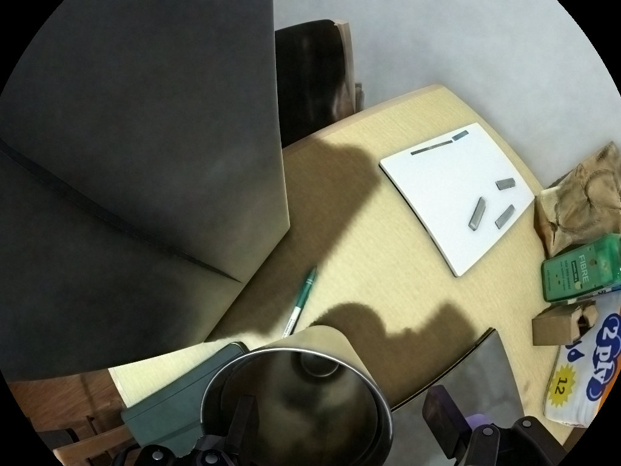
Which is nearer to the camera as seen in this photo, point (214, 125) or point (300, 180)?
point (214, 125)

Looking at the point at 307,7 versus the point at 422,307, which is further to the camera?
the point at 307,7

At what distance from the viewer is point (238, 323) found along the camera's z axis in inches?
10.19

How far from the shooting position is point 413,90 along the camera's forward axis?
1.715ft

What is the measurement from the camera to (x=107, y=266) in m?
0.071

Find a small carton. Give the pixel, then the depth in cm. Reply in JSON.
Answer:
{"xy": [553, 334], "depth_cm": 19.3}

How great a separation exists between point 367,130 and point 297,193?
0.170 m

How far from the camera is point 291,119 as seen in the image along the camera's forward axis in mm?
459

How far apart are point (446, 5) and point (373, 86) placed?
384 millimetres

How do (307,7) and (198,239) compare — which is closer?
(198,239)

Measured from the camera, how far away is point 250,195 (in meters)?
0.154

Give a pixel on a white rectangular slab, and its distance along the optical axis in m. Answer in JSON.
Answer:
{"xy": [456, 190], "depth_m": 0.312}

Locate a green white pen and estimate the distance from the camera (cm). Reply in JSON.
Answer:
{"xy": [304, 292], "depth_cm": 26.4}

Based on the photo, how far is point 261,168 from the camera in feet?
0.474

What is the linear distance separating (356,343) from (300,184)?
0.223m

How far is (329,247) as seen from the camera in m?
0.293

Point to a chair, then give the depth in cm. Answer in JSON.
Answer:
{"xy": [349, 71], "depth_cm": 47.9}

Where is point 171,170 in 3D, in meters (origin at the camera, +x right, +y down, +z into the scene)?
(-0.055, -0.025, 0.080)

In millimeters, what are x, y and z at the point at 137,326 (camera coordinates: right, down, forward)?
(-108, 58, 111)

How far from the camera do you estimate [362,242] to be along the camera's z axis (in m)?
0.295

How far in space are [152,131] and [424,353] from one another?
1.073ft
